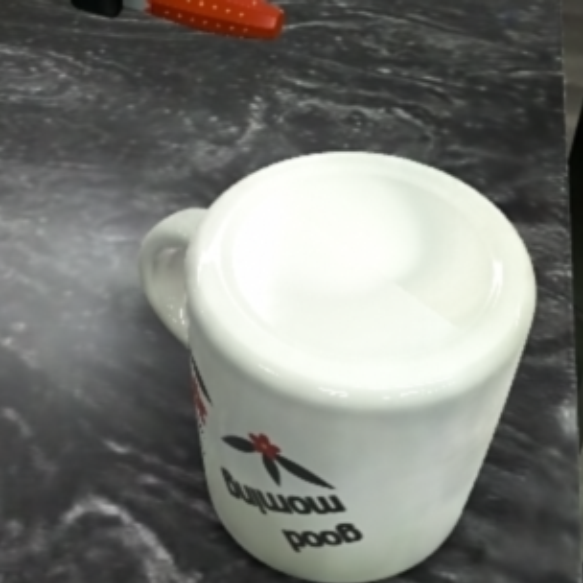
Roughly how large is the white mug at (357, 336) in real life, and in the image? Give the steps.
Actual size ≈ 13.0 cm
Edges: (299, 157), (428, 555)
Apparent size = √((428 − 299)² + (555 − 157)²) = 418 px
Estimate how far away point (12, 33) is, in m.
0.580
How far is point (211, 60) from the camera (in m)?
0.577
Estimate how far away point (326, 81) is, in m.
0.572
